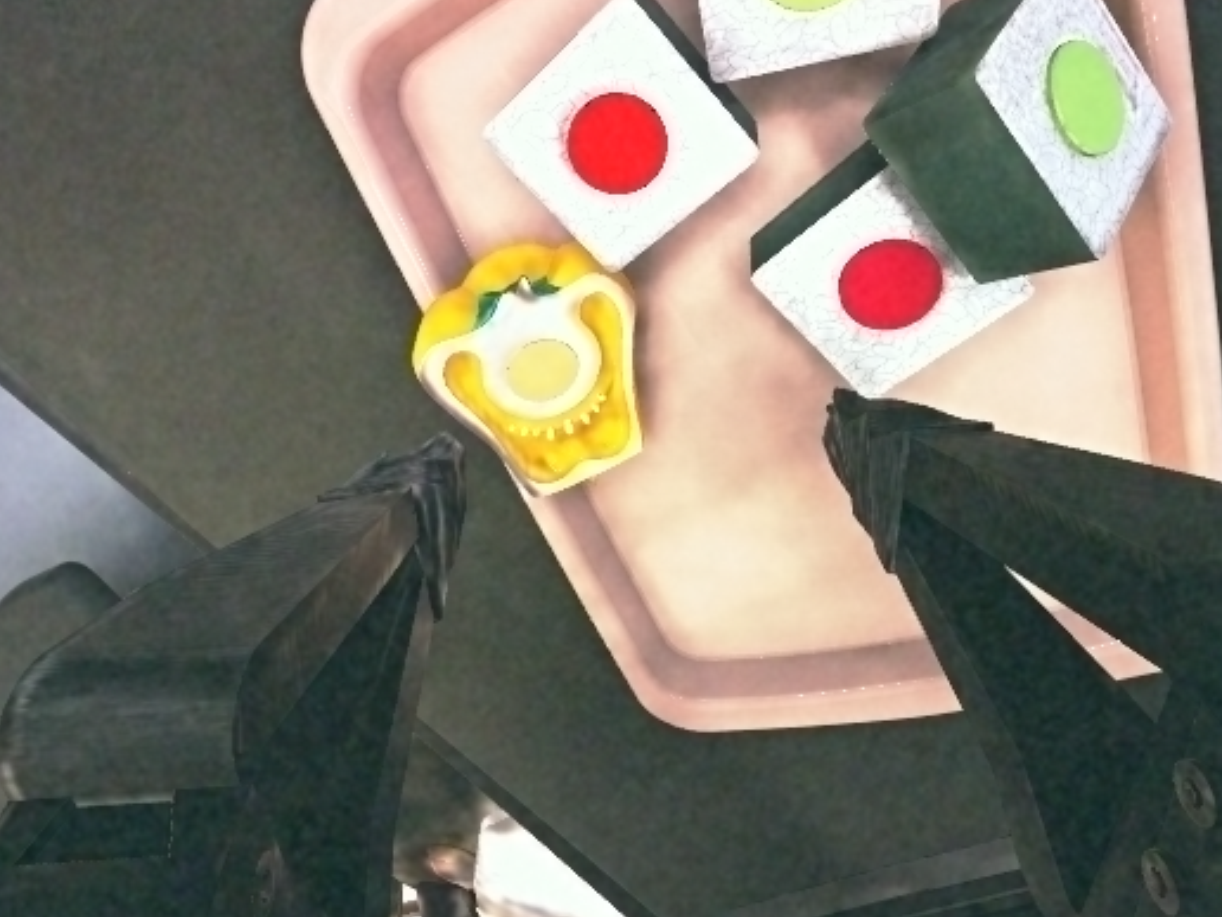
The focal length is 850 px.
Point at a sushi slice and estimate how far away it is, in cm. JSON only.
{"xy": [1002, 98], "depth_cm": 12.2}
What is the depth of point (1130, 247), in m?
0.166
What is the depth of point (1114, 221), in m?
0.132
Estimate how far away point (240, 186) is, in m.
0.196
